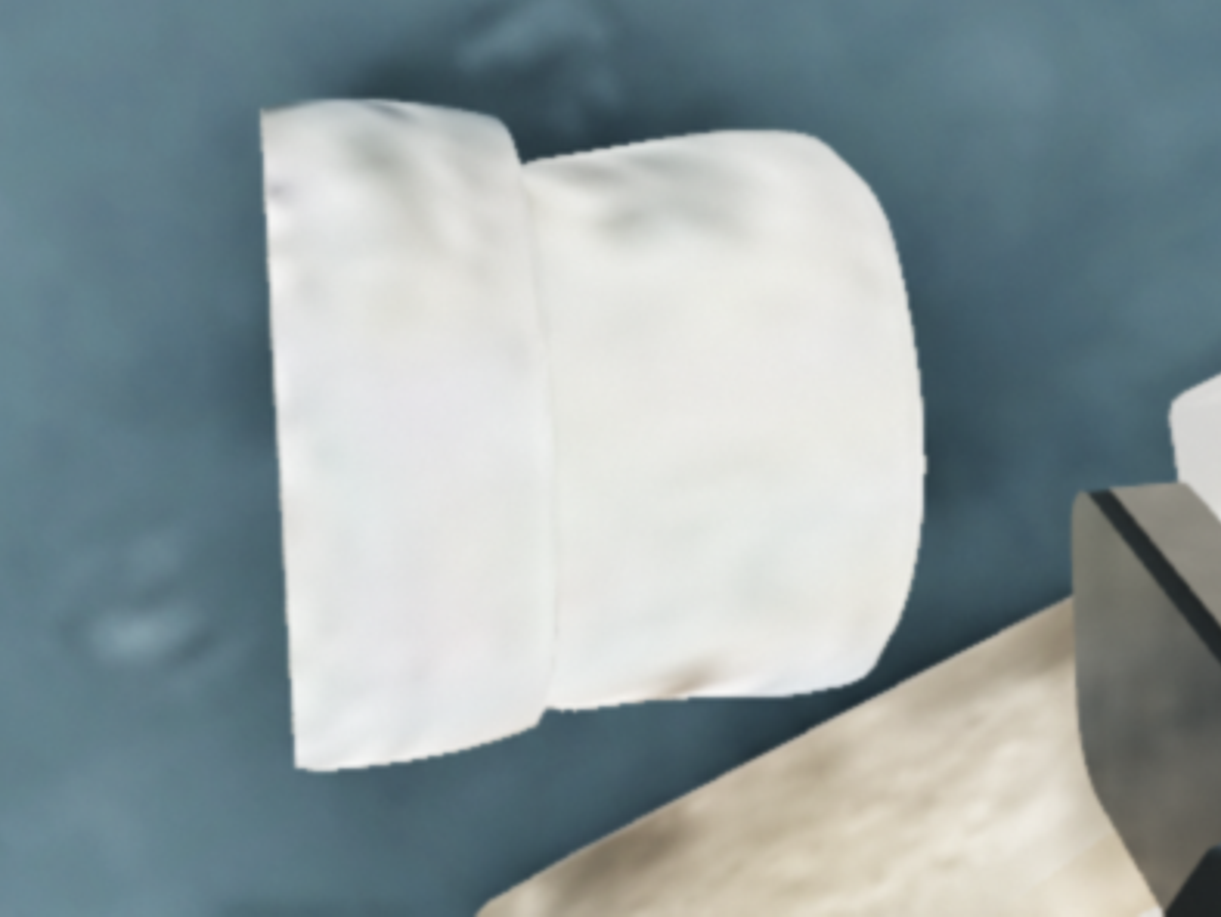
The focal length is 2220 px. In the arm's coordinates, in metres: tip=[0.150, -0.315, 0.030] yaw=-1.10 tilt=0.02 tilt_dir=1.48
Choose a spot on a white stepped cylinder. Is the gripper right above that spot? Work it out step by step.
White stepped cylinder: pixel (760, 518)
Spot straight below the gripper: (508, 601)
Offset right in the image ≈ 0.019 m
Offset up in the image ≈ 0.004 m
Image right, in the arm's axes = (cos(yaw), sin(yaw)) = (cos(-1.10), sin(-1.10)) = (0.454, -0.891)
Image up, in the arm's axes = (-sin(yaw), cos(yaw)) = (0.891, 0.454)
Move = offset right × image right + offset up × image up = 0.019 × (0.454, -0.891) + 0.004 × (0.891, 0.454) = (0.012, -0.015) m
Goal = tip + move = (0.150, -0.315) + (0.012, -0.015) = (0.162, -0.330) m
Length of the move = √(0.012² + (-0.015)²) = 0.019 m
Lined up (within 0.02 m)? 0.019 < 0.02, so yes
